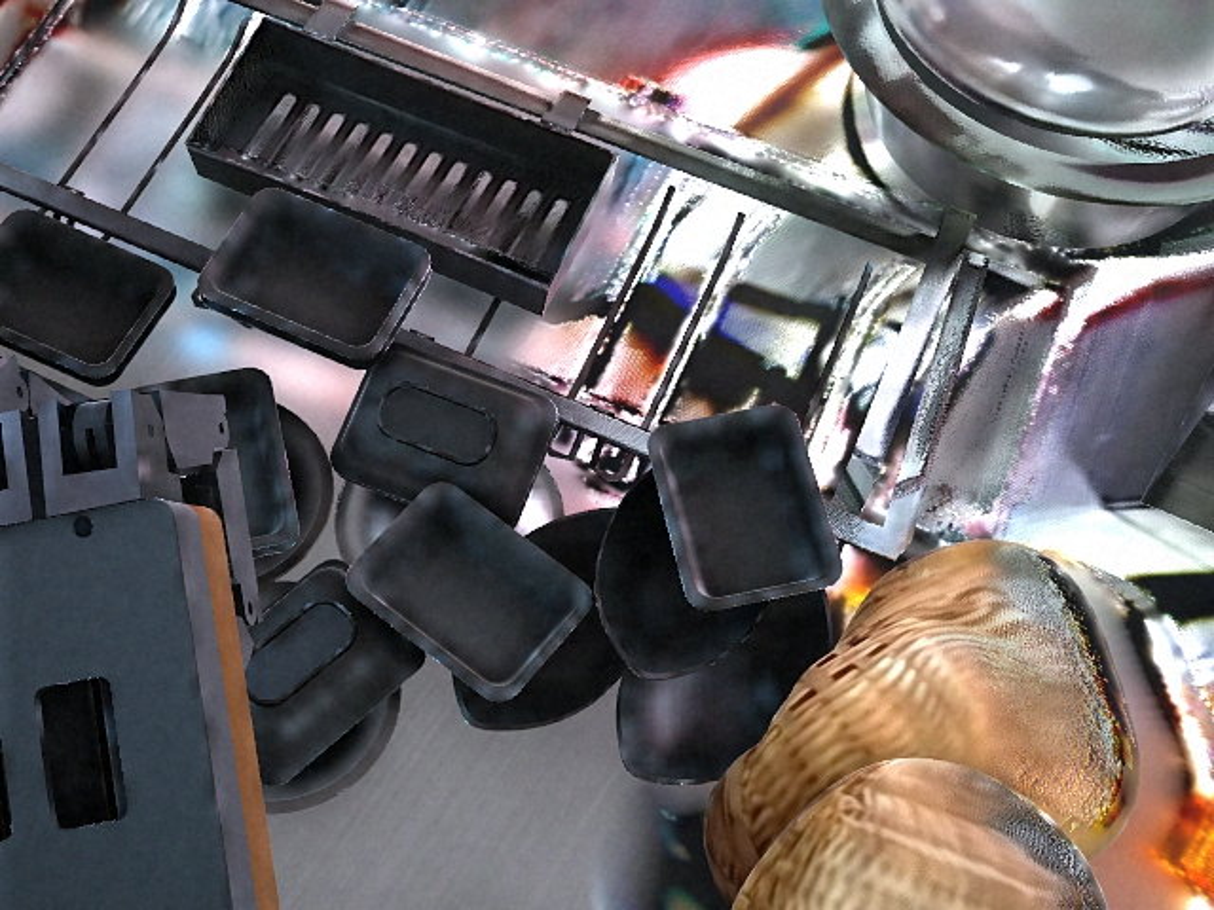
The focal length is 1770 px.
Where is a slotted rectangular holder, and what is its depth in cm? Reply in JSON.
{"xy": [321, 143], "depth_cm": 92.5}
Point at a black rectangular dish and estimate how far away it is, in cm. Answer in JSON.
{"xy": [763, 514], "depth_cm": 78.5}
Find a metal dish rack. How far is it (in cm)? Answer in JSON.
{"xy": [856, 533], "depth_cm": 80.9}
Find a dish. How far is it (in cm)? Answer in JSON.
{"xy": [50, 304], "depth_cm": 86.5}
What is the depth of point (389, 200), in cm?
91.0
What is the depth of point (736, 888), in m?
0.743
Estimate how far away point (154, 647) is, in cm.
43.5
